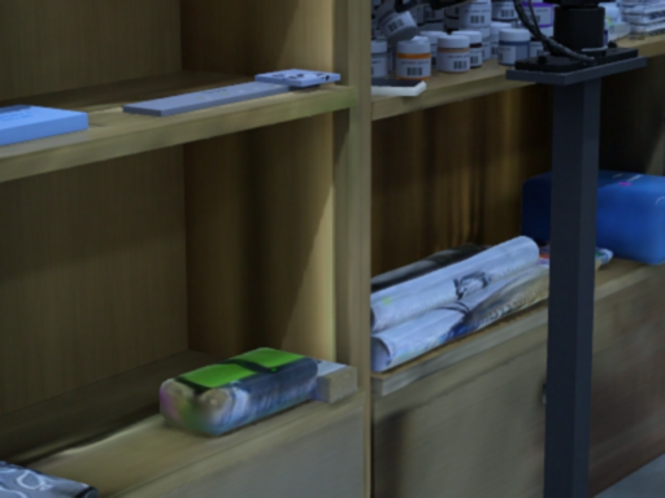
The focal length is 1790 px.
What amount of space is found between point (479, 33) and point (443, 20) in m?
0.151

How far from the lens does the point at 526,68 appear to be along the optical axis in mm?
2127

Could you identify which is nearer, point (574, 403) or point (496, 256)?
point (574, 403)

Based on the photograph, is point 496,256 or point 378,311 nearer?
point 378,311

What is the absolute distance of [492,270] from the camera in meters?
2.657

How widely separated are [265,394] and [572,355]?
39.0 centimetres

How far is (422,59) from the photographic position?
249.8 centimetres

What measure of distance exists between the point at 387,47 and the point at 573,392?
0.599 meters

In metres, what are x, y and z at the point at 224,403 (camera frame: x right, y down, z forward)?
(-0.131, 0.187, 2.155)

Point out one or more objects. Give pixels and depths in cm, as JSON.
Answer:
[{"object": "paper roll", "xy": [482, 272], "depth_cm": 263.7}, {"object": "rounded rectangular pack", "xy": [242, 380], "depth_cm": 219.9}, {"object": "paint jar", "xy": [456, 65], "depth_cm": 256.4}, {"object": "flat rectangular slab", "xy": [256, 88], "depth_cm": 219.8}, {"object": "flat blue box", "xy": [40, 122], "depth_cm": 190.0}, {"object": "paper rolls", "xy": [529, 289], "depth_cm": 269.8}]

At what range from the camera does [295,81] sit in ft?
7.270

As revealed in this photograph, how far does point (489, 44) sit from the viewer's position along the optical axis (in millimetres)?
2696

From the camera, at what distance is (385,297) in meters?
2.456

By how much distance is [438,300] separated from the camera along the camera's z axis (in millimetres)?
2550

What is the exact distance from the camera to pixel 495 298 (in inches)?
103.70

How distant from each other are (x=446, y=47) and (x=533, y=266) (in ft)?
1.323

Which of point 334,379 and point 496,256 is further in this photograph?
point 496,256

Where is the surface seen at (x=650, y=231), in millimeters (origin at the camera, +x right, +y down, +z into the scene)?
(529, -29, 2980)
